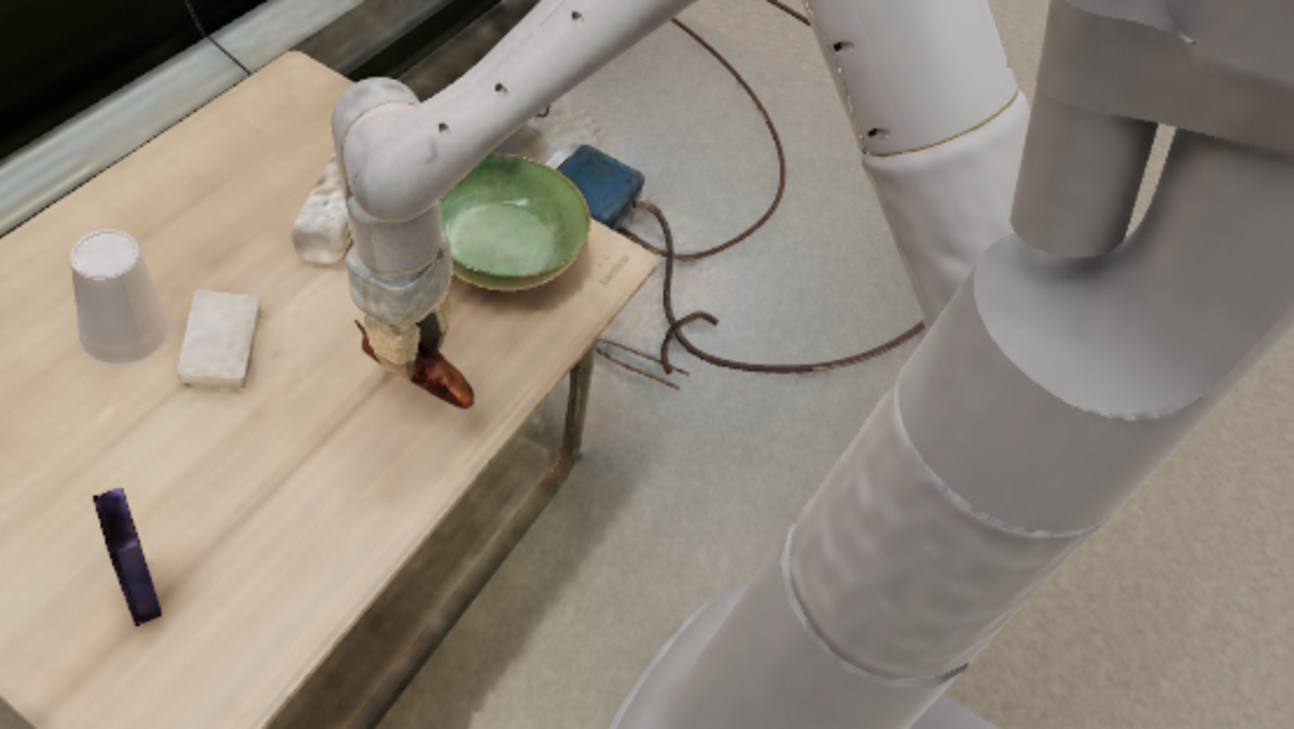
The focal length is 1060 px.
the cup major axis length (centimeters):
14.6
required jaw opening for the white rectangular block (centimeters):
7.4
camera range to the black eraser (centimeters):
83.5
